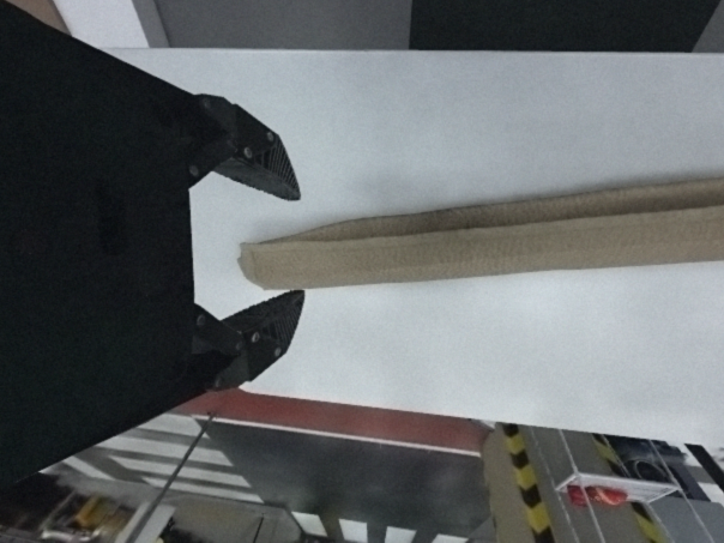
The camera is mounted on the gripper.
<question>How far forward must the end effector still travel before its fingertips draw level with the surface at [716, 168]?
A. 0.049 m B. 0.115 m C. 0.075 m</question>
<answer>C.</answer>
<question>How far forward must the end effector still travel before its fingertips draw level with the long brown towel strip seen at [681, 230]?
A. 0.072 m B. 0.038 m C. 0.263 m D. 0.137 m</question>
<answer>A.</answer>
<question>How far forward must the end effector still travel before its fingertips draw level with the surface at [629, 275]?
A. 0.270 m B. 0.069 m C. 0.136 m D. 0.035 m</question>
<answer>C.</answer>
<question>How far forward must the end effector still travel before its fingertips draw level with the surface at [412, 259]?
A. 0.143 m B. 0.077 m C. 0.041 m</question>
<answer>B.</answer>
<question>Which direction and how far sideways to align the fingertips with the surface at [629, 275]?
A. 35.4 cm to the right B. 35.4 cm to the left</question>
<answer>A.</answer>
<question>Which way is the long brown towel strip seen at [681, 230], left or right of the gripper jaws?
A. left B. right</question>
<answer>B.</answer>
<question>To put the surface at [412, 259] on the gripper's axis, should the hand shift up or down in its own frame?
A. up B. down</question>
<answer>B.</answer>
